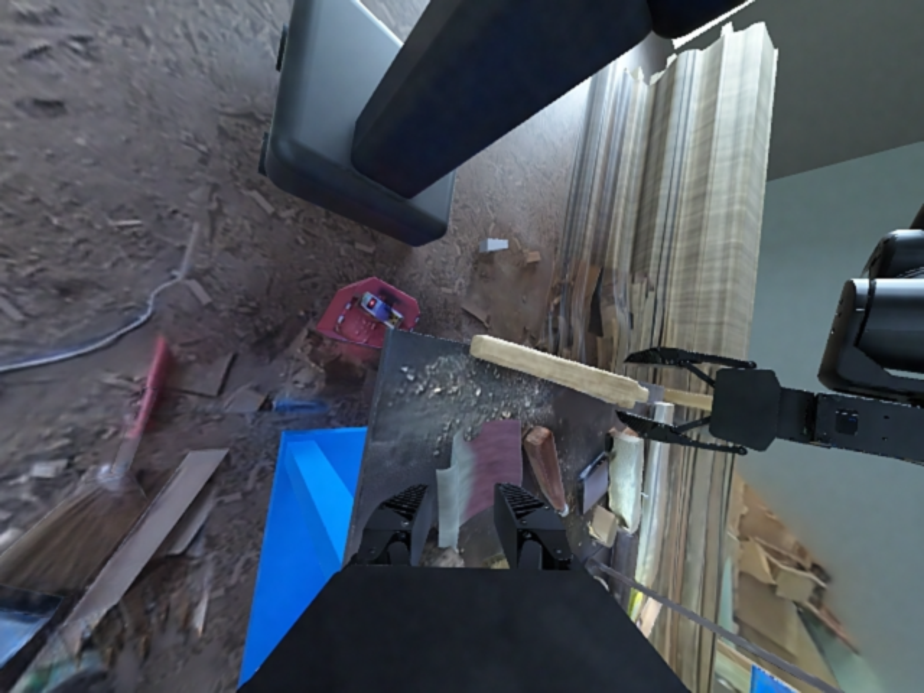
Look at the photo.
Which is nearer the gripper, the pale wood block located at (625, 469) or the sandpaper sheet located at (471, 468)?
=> The sandpaper sheet sits closer.
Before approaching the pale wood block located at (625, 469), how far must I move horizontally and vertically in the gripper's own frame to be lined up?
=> It's 27.9 centimetres to the right and 7.5 centimetres down in the gripper's frame.
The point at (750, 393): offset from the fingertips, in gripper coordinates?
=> The TCP reaches the point at (750, 393) after a tool-frame translation of 29.1 centimetres to the right, 6.6 centimetres up and 8.3 centimetres forward.
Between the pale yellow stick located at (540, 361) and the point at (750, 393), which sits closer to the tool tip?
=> the pale yellow stick located at (540, 361)
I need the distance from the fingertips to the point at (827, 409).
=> 30.9 centimetres away.
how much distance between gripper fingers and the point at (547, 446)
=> Around 15.7 centimetres to the point at (547, 446).
